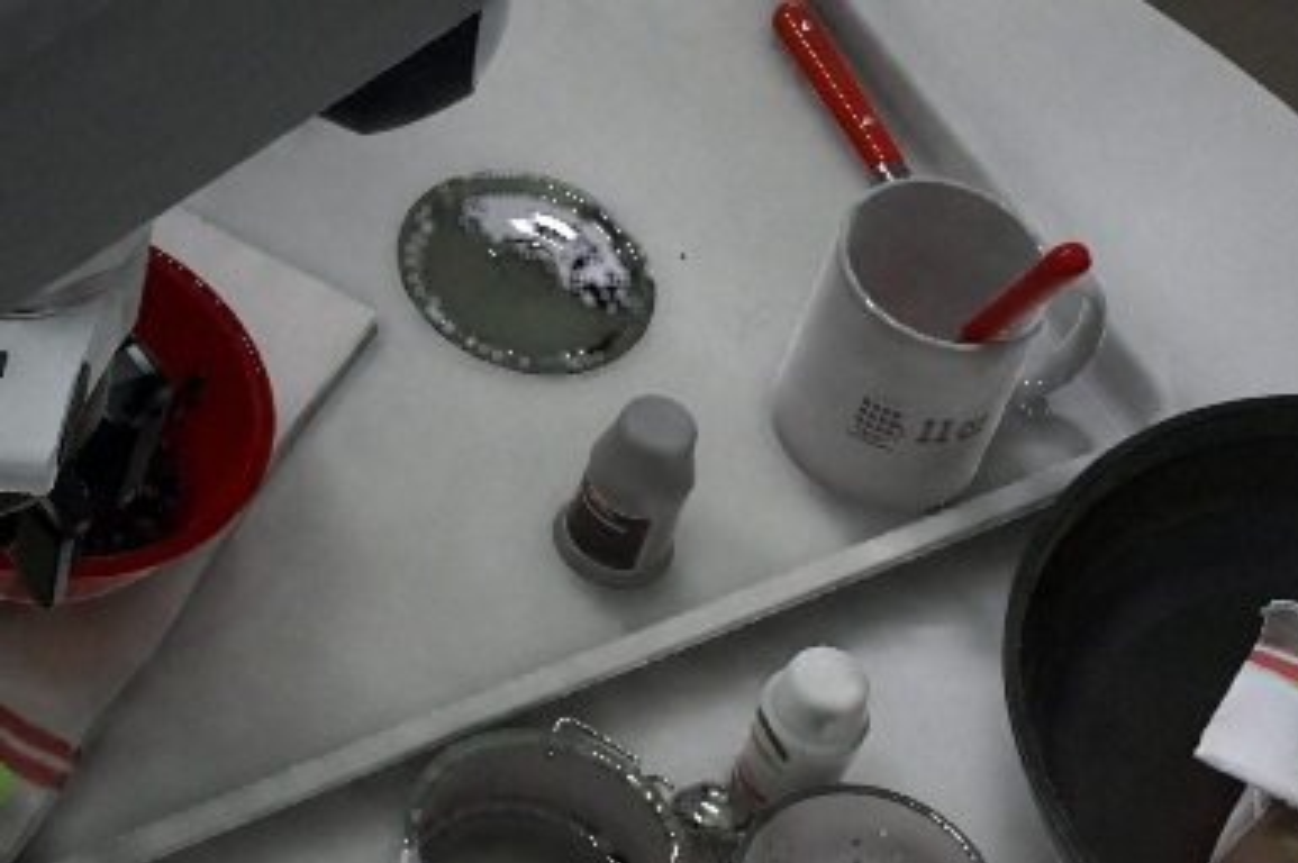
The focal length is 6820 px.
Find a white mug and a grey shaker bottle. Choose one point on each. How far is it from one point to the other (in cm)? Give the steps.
White mug: pixel (911, 392), depth ≈ 248.3 cm
Grey shaker bottle: pixel (638, 541), depth ≈ 246.2 cm
Gap in the image plane ≈ 11.3 cm
Depth gap = 248.3 − 246.2 = 2.1 cm
Total distance = √(gap in the image plane² + depth gap²) = √(11.3² + 2.1²) = 11.5 cm
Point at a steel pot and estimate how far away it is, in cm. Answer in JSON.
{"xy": [524, 837], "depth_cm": 240.1}
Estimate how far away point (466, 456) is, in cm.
249.7
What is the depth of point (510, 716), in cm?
240.1
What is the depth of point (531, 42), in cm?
263.3
